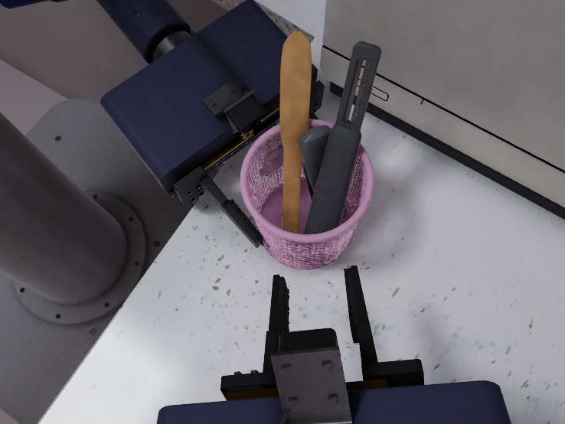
Operator: Can you tell how far the wooden spatula at pixel (x=299, y=94) is from the camera?
a: 0.232 m b: 0.349 m c: 0.103 m d: 0.155 m
Robot: b
Operator: From the camera's point of view, how much farther is the spot at (x=200, y=21) than the spot at (x=299, y=127)?
a: 0.347 m b: 0.179 m
Robot: a
Operator: Give me the depth of the grey peeler at pixel (x=343, y=158).
a: 0.620 m b: 0.352 m
Robot: b
Operator: For this image, determine the depth of the spot at (x=14, y=383).
a: 0.922 m b: 0.439 m
Robot: a
Operator: I wonder if the spot at (x=452, y=53) is further away from the camera than the spot at (x=47, y=46).
a: No b: Yes
Robot: a
Operator: Does the camera see the spot at (x=182, y=0) from a shorter distance than the spot at (x=269, y=229)?
a: Yes b: No
Robot: b
Operator: How far from the spot at (x=299, y=127) is the wooden spatula at pixel (x=299, y=94)?
a: 0.046 m b: 0.023 m
Robot: b
